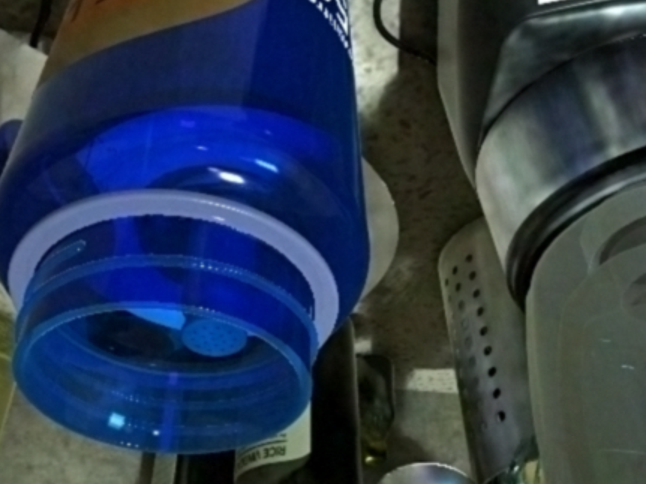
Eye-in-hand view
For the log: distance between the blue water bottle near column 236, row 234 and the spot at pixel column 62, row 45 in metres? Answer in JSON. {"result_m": 0.073}
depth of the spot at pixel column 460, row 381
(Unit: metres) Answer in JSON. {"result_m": 0.485}
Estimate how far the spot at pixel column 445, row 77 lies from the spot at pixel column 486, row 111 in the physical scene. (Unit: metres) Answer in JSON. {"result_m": 0.065}
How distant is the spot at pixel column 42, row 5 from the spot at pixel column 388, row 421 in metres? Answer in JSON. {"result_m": 0.432}
